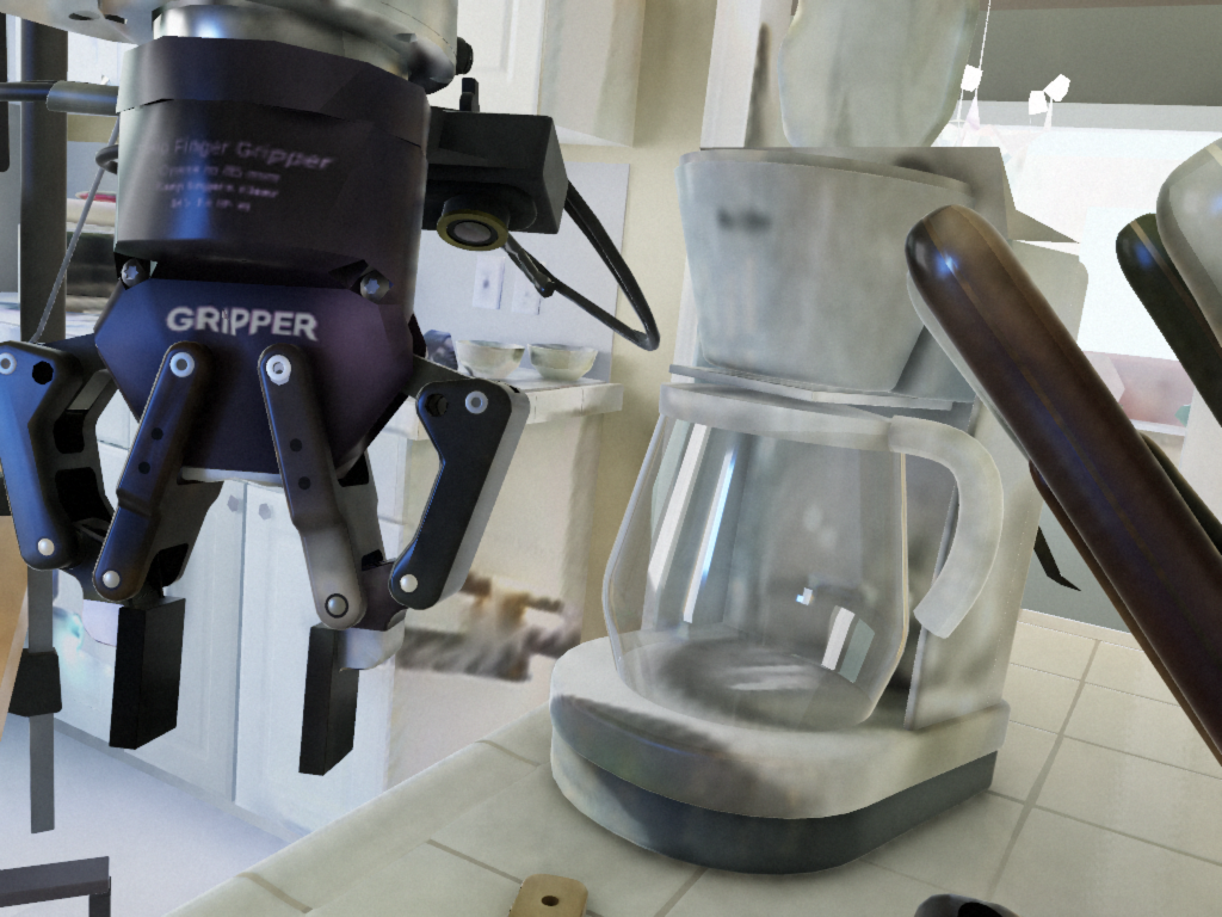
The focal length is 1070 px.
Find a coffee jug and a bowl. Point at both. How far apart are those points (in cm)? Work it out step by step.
Coffee jug: at (798, 504), depth ≈ 46.4 cm
Bowl: at (469, 355), depth ≈ 202.0 cm
Offset across the image ≈ 40.9 cm
Depth offset = 202.0 − 46.4 = 155.6 cm
Straight-line distance = √(offset across the image² + depth offset²) = √(40.9² + 155.6²) = 160.9 cm
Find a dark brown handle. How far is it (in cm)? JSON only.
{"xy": [1096, 479], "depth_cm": 21.2}
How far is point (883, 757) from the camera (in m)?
0.480
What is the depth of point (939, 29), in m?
0.566
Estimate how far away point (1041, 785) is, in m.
0.584
